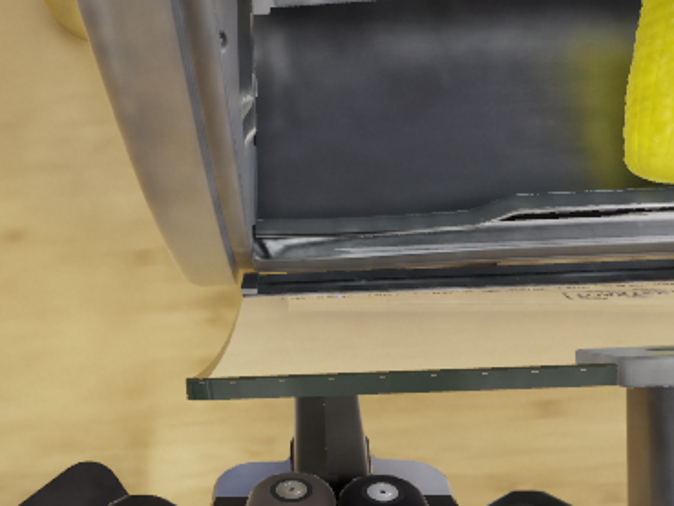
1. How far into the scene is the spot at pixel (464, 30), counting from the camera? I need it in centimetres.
33.7
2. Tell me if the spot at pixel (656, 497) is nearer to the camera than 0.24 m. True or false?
True
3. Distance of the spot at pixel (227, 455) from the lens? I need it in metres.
0.346
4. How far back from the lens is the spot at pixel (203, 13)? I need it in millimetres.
172
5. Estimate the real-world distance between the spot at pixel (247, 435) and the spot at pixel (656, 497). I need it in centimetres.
23.9
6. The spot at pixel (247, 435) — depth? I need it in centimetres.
34.9
